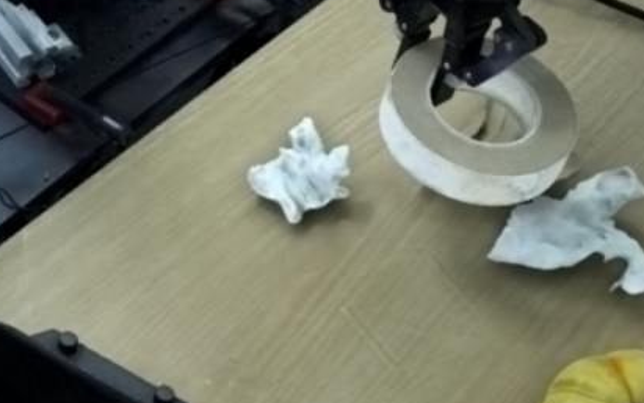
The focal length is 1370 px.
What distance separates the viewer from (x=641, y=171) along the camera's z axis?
115.3 cm

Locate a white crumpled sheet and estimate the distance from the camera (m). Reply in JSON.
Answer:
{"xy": [591, 206], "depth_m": 1.068}

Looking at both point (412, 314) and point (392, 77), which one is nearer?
point (392, 77)

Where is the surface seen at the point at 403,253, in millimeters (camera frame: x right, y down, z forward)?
(60, 38, 1043)

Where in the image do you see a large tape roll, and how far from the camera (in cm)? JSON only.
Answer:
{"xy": [453, 157], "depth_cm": 89.8}

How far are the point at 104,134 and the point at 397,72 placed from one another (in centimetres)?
31.6

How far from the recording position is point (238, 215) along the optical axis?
1.033m

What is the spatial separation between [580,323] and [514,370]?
7.3 centimetres

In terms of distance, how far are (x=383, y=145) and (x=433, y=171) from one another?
0.210 metres

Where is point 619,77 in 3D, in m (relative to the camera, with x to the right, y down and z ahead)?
(0.256, -0.108, 1.225)

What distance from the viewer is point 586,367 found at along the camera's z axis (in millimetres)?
931

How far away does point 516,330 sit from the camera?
101.8 centimetres

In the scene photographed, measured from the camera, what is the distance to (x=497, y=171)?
2.947 feet

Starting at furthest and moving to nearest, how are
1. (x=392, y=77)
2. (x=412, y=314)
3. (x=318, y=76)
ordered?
(x=318, y=76) → (x=412, y=314) → (x=392, y=77)

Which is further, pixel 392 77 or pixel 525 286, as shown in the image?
pixel 525 286

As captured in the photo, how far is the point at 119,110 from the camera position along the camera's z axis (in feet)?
3.982

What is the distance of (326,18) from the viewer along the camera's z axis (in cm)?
120.0

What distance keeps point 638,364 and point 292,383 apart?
22.7 centimetres

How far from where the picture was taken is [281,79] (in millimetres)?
1138
